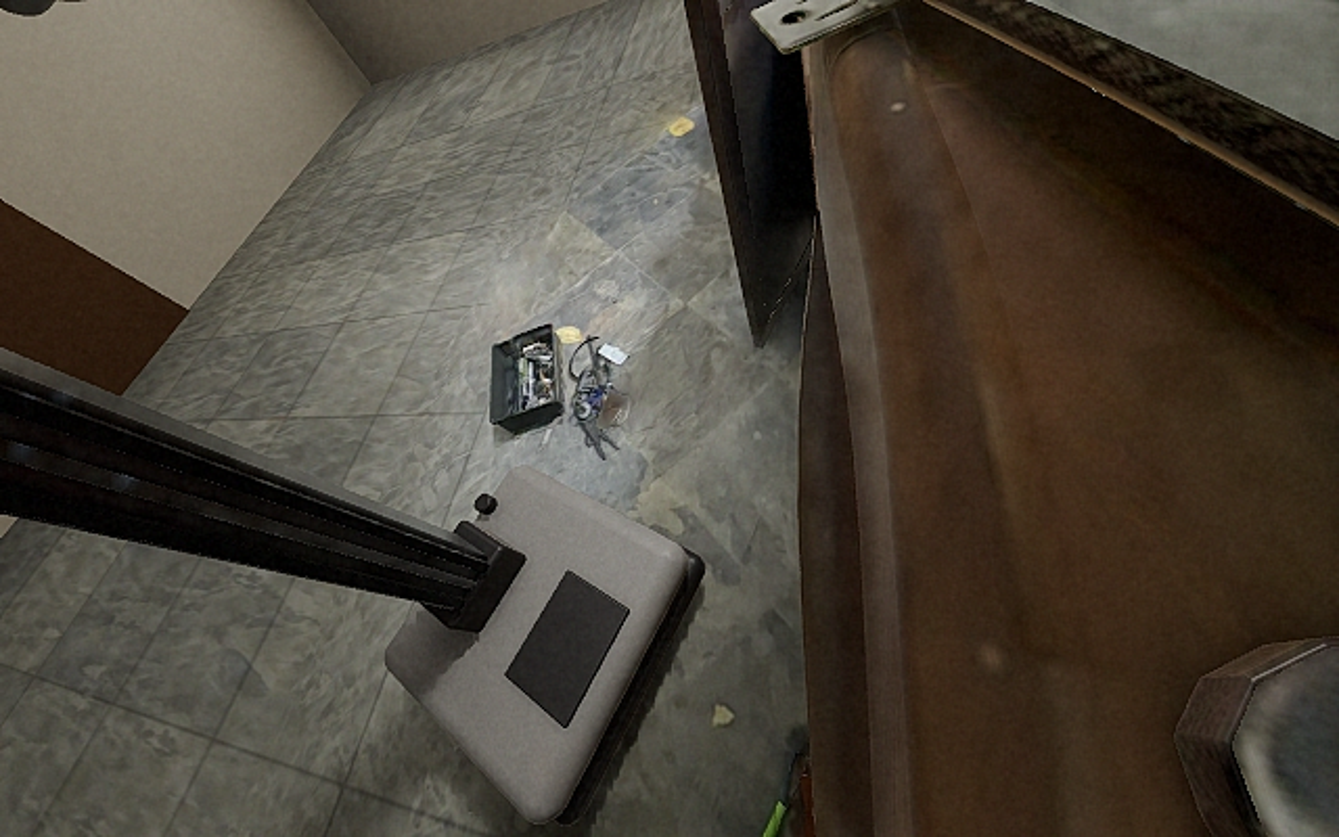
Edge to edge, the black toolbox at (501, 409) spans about 0.23 m.
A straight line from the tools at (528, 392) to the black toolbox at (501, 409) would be 0.09 m long.
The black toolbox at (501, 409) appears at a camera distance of 1.34 m.
